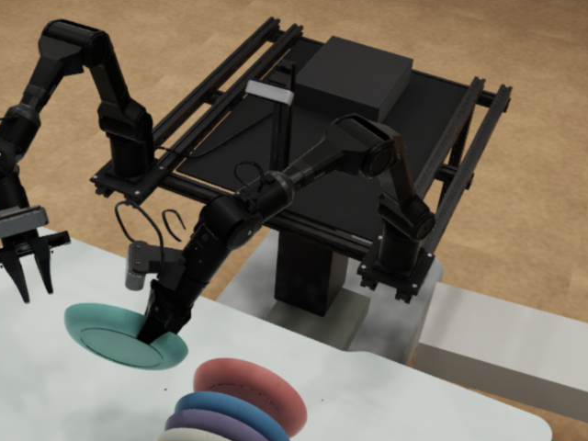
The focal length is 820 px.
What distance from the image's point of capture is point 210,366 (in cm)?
129.5

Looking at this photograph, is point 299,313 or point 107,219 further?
point 107,219

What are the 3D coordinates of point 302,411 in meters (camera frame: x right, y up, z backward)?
(0.014, -0.301, -1.296)

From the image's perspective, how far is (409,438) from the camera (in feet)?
4.67

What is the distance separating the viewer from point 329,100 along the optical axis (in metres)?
1.98

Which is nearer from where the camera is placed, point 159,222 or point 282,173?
point 282,173

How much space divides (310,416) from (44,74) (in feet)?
2.42

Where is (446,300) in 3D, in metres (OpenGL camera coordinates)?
(0.374, -0.197, -2.010)

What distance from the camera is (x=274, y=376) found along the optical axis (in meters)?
1.27

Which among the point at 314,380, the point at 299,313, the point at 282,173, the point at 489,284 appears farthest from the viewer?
the point at 489,284

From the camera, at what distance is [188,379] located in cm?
148.9

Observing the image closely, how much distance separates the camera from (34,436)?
1.37m

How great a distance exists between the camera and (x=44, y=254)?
1.28 m

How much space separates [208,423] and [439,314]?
91.8 cm

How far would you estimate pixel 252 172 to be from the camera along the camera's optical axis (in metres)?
1.83

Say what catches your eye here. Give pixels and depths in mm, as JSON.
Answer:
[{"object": "green plate", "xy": [104, 334], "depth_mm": 1229}]

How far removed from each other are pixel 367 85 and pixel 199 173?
0.48 meters

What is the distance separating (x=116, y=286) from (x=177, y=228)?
1.35 meters
